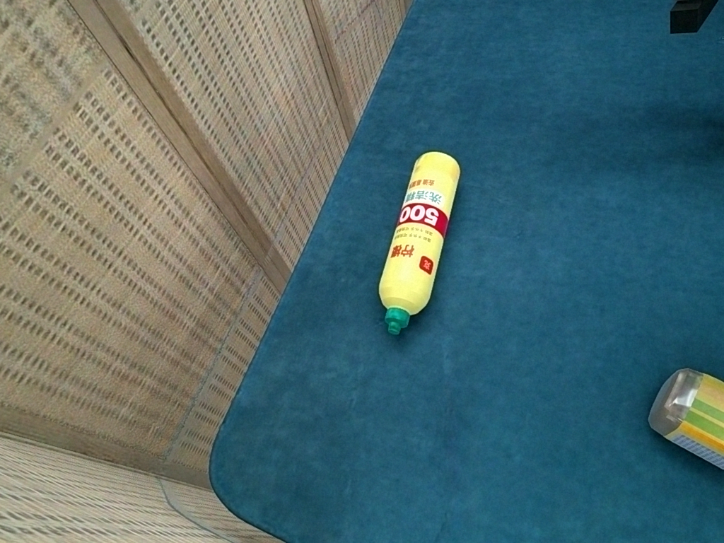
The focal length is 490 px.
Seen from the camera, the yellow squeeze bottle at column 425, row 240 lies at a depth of 22.0 inches.
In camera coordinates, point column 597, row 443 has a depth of 18.7 inches.
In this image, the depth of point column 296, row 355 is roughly 22.9 inches.
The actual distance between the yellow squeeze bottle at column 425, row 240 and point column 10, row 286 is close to 20.5 inches.
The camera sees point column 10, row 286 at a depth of 24.4 inches.
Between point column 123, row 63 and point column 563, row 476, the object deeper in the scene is point column 123, row 63.
